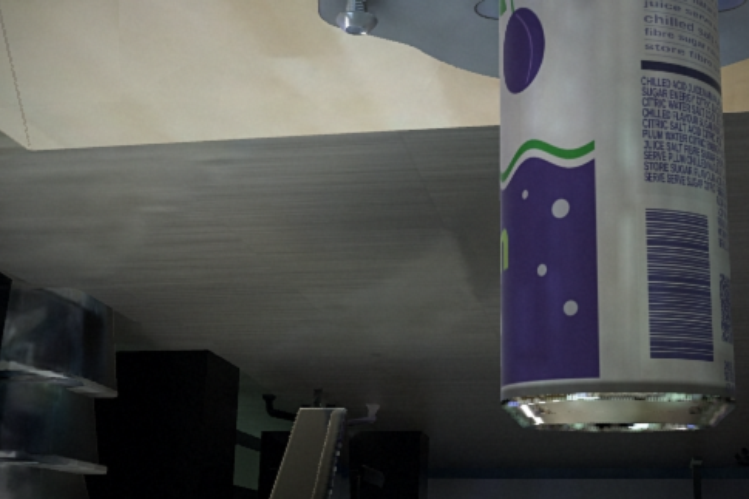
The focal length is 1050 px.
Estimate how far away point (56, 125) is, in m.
0.495
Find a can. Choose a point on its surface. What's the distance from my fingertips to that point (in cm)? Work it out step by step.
Where the fingertips would meet: pixel (616, 429), depth ≈ 17.2 cm
Can: pixel (606, 184), depth ≈ 22.4 cm
Ahead = object depth − fingertip depth = 22.4 − 17.2 = 5.2 cm
Right of the fingertips ≈ 0.7 cm
Down from the fingertips ≈ -4.5 cm
Straight-line distance = √(ahead² + right² + down²) = √(5.2² + 0.7² + (-4.5)²) = 6.9 cm
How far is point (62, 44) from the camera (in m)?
0.418
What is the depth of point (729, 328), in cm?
23.2
